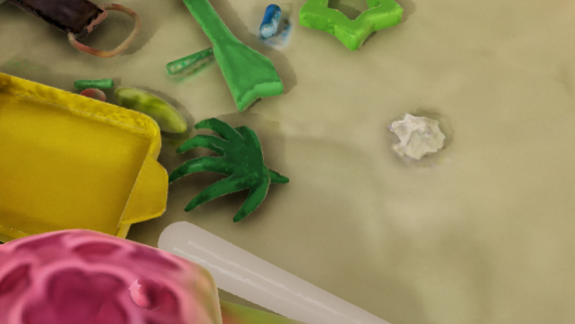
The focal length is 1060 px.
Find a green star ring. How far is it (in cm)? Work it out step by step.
Pixel: (356, 29)
Opposite edges: (299, 22), (400, 22)
Size in the image = 400 - 299 = 101 px
True size ≈ 4.8 cm
Depth = focal length × true size / size in the image = 1060 × 4.8 / 101 = 50.4 cm
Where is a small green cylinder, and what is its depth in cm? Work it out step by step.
Pixel: (100, 83)
Opposite edges: (73, 84), (113, 83)
Size in the image = √((113 - 73)² + (84 - 83)²) = 40 px
True size ≈ 1.8 cm
Depth = focal length × true size / size in the image = 1060 × 1.8 / 40 = 47.7 cm
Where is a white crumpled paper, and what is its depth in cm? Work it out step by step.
Pixel: (418, 142)
Opposite edges: (390, 131), (443, 145)
Size in the image = √((443 - 390)² + (145 - 131)²) = 55 px
True size ≈ 2.4 cm
Depth = focal length × true size / size in the image = 1060 × 2.4 / 55 = 46.3 cm
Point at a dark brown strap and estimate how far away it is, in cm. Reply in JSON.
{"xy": [68, 16], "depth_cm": 49.0}
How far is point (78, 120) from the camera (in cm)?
46.0
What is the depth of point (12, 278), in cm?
33.9
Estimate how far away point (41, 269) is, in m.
0.339
